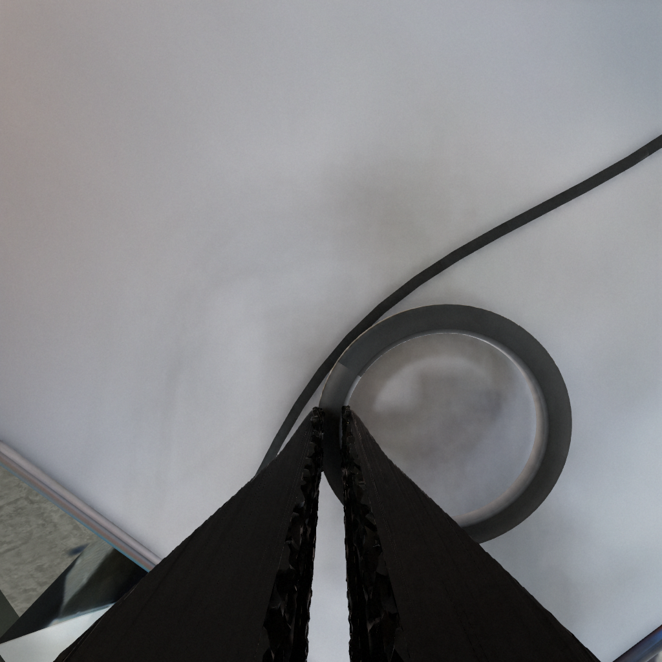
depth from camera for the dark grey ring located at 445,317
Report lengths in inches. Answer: Its depth is about 4in.
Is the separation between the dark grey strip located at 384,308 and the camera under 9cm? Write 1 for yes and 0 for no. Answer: 0
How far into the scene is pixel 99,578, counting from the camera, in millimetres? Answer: Roughly 984mm from the viewpoint.
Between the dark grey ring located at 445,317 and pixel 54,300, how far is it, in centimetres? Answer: 18cm
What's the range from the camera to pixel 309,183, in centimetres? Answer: That's 12cm.
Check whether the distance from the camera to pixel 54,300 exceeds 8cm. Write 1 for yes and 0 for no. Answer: 1
